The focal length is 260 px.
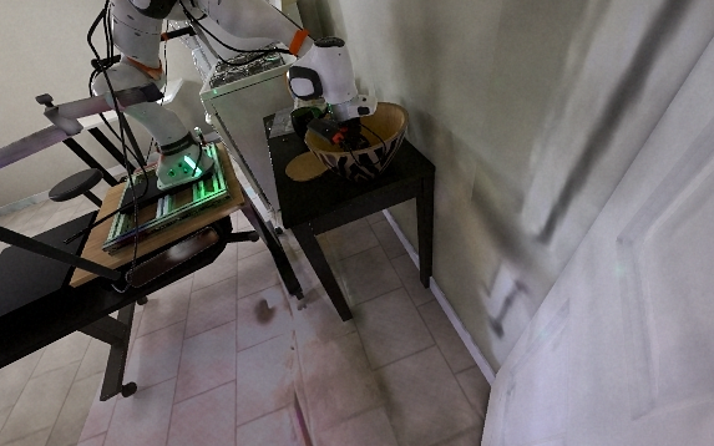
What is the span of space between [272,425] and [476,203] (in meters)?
1.15

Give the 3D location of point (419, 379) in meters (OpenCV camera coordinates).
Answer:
(0.248, 0.627, 1.079)

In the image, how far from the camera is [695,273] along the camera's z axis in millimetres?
190

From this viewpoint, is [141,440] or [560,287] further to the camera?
[141,440]

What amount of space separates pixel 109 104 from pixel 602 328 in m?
0.78

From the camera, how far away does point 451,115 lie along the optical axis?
619mm

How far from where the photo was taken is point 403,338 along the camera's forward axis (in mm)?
1194

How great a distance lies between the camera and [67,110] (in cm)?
40.7

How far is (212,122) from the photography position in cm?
141.3

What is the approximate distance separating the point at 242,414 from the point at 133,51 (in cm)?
136.0

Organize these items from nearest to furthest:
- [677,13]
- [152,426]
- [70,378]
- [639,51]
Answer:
[677,13] → [639,51] → [152,426] → [70,378]

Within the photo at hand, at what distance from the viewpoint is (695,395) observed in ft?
0.58

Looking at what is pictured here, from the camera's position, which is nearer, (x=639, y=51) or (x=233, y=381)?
(x=639, y=51)

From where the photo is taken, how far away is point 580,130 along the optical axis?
14.12 inches

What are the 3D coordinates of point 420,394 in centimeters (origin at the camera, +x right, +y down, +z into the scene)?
(24.5, 66.5, 104.5)

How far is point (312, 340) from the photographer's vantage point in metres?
1.26

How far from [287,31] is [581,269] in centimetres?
81.6

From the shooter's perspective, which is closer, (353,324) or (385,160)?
(385,160)

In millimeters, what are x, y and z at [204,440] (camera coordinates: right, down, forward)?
(-625, 887, 1060)

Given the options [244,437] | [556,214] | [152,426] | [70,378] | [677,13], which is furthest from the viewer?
[70,378]

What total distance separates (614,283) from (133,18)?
1.08m

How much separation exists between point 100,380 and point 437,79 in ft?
6.70

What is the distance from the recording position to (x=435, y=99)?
0.66 m
